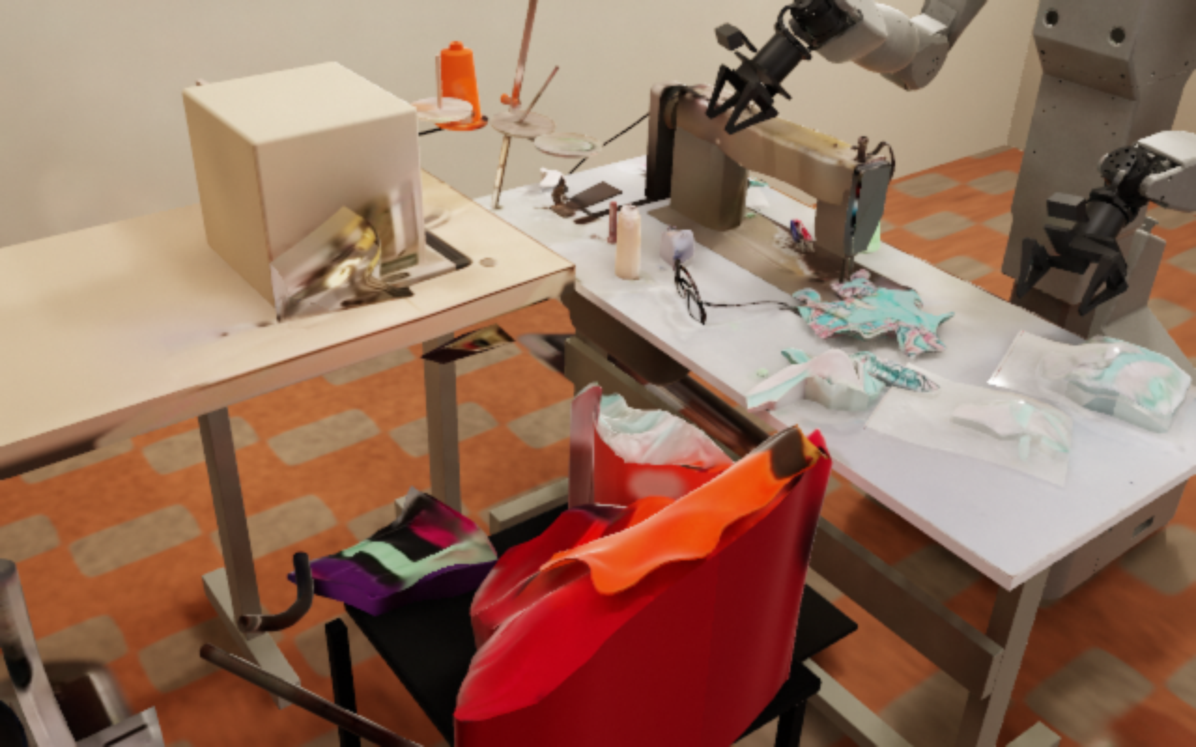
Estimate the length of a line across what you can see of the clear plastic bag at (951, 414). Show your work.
True size ≈ 24.3 cm
Edges: (885, 395), (1070, 449)
Size in pixels = √((1070 - 885)² + (449 - 395)²) = 193 px
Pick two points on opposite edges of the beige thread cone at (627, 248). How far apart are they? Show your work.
True size ≈ 11.8 cm
Edges: (627, 205), (627, 279)
Size in pixels = 279 - 205 = 74 px
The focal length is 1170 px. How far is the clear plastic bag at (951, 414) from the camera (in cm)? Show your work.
Depth = focal length · true size / size in pixels = 1170 · 24.3 / 193 = 147.3 cm
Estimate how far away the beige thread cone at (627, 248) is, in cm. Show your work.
Depth = focal length · true size / size in pixels = 1170 · 11.8 / 74 = 186.6 cm
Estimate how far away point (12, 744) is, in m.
1.753
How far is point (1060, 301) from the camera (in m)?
2.178
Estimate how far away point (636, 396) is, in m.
2.206
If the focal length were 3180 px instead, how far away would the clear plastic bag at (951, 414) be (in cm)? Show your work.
Depth = focal length · true size / size in pixels = 3180 · 24.3 / 193 = 400.4 cm
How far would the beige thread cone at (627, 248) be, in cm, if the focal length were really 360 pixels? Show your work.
Depth = focal length · true size / size in pixels = 360 · 11.8 / 74 = 57.4 cm
